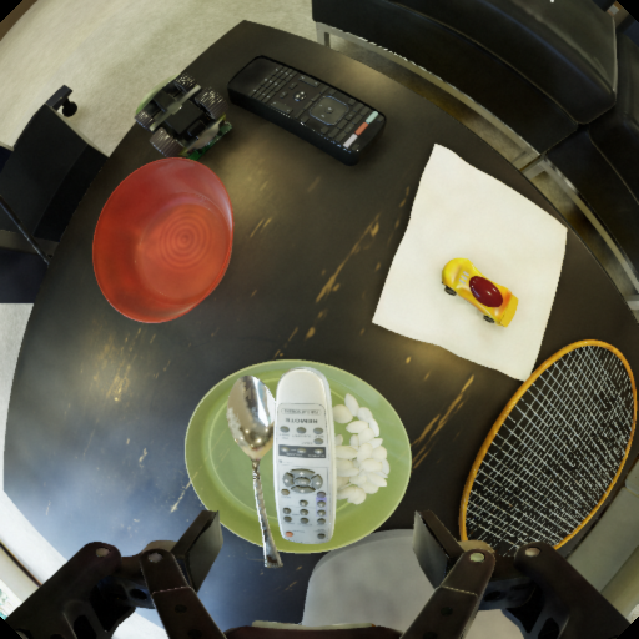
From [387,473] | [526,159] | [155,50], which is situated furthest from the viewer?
[155,50]

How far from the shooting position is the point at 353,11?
0.402 meters

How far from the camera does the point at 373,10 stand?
0.377 metres

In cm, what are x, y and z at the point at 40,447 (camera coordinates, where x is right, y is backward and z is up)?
(-35.3, -23.8, -16.2)

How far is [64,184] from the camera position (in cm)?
47.0

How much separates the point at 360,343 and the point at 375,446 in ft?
0.283

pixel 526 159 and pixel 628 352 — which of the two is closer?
pixel 628 352

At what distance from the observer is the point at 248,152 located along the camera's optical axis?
22.6 cm

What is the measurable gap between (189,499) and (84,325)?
0.200m

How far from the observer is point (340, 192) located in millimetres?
227

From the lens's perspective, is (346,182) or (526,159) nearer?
(346,182)

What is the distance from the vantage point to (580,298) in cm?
23.0

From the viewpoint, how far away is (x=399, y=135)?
225 mm

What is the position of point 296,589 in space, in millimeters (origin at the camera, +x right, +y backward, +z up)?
(-26, -242, -305)

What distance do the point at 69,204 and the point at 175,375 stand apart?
0.667 m

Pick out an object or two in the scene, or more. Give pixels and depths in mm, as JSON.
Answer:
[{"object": "white napkin", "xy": [442, 209], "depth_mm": 223}, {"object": "silver remote controller", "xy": [292, 438], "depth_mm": 202}, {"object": "red bowl", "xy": [151, 222], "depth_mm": 226}, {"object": "silver spoon", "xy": [245, 418], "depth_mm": 228}, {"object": "badminton racket", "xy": [501, 419], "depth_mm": 223}, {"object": "toy car", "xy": [496, 308], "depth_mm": 212}]

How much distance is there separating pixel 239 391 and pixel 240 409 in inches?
0.70

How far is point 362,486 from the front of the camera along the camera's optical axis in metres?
0.231
